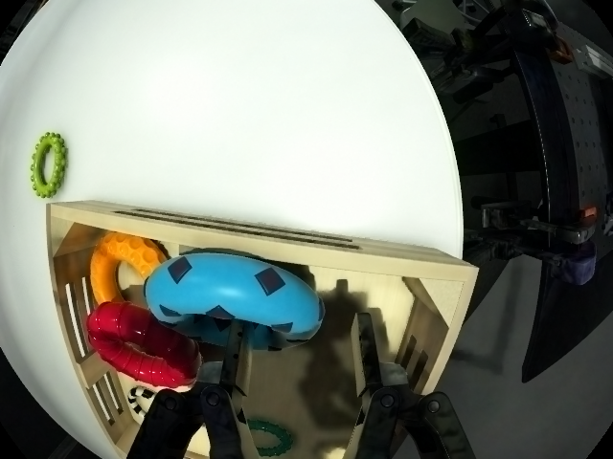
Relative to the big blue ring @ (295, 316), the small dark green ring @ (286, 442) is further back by 7 cm.
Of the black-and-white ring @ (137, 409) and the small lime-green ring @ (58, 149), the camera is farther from the black-and-white ring.
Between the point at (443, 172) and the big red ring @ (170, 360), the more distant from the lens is the point at (443, 172).
